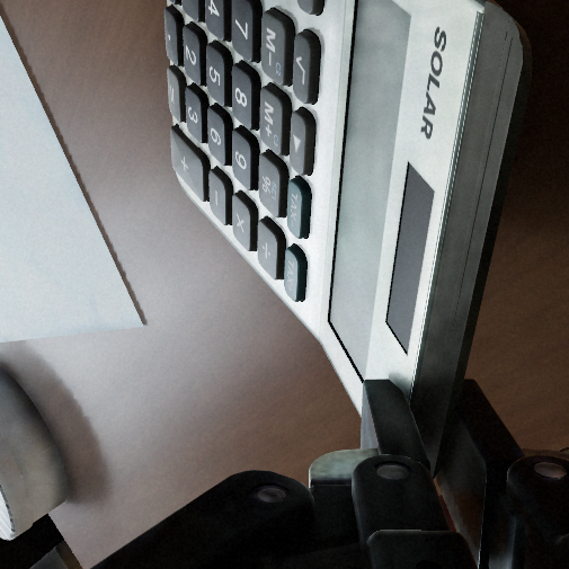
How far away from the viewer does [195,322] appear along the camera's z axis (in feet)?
1.048

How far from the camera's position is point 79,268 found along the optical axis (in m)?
0.370

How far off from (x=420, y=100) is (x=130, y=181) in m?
0.194

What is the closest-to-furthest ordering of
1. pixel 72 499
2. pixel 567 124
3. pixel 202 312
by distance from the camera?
pixel 567 124 < pixel 202 312 < pixel 72 499

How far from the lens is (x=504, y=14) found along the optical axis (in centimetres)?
11.0

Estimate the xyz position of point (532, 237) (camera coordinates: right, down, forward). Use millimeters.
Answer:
(56, -11, 192)

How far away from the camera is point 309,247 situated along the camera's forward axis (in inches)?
7.73

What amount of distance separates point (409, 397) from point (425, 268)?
28 millimetres

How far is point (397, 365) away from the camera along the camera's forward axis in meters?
0.161

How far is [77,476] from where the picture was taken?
0.499m

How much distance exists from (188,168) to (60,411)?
0.889 feet

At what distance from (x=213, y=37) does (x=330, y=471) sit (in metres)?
0.120

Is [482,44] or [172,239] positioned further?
[172,239]

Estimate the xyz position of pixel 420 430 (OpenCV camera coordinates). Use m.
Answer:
(0.026, 0.028, 0.160)

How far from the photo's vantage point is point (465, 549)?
0.321 feet

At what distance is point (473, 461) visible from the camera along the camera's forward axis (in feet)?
0.462

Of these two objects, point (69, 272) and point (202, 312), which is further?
point (69, 272)
